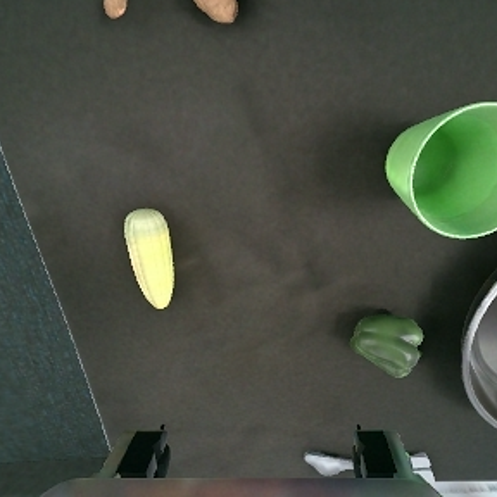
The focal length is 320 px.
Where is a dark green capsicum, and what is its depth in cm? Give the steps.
Pixel: (394, 346)
Edges: (374, 362), (404, 317)
Span in pixels = √((404 - 374)² + (362 - 317)²) = 54 px
True span ≈ 4.7 cm
Depth = focal length × true span / span in pixels = 320 × 4.7 / 54 = 27.9 cm
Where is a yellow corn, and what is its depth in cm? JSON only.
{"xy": [149, 226], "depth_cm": 24.5}
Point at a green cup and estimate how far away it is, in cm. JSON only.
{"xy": [428, 168], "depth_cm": 25.5}
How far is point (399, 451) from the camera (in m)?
0.10
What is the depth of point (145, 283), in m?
0.26
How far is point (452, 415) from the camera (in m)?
0.35
